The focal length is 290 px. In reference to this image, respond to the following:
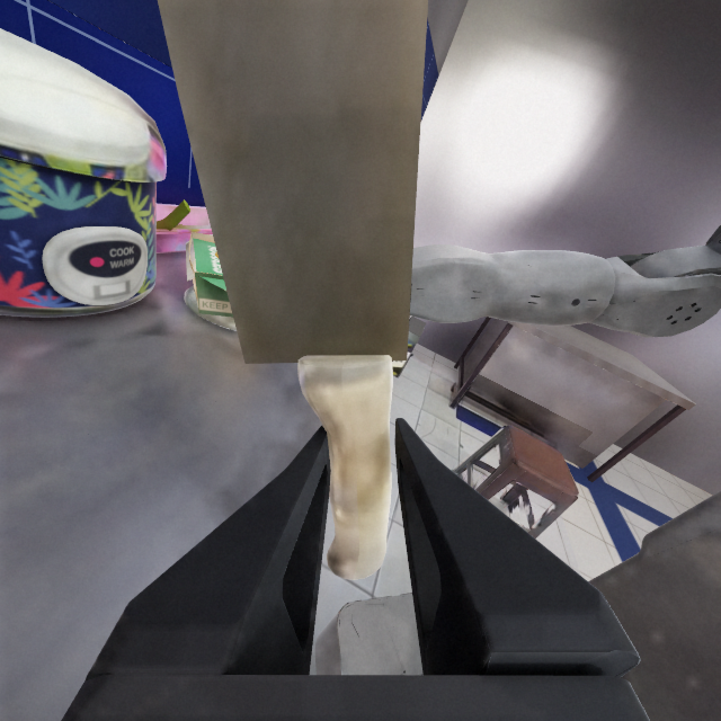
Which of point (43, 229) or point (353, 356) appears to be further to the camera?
point (43, 229)

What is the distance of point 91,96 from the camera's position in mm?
299

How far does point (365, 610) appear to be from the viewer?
74.8 centimetres

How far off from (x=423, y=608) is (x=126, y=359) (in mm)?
426

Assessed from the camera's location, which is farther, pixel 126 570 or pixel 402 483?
pixel 126 570

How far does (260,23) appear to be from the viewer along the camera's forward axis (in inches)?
2.39

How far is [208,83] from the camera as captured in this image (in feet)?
0.216

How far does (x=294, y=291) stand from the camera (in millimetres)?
88

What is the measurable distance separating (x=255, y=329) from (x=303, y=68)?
66 mm

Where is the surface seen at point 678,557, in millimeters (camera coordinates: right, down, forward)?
(318, 196, 289)

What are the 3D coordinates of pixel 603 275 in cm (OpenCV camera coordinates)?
(31.5, -11.0, 37.5)

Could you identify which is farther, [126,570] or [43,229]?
[43,229]

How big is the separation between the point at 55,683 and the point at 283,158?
0.951 feet

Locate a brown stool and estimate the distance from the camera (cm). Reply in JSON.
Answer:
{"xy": [513, 444], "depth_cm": 121.9}

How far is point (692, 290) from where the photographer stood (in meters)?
0.372

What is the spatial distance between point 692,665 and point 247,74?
52.4 cm

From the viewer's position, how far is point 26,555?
0.197 metres

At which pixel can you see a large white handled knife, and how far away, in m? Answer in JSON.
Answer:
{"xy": [345, 125], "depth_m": 0.068}

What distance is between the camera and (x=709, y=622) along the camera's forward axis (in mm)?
265
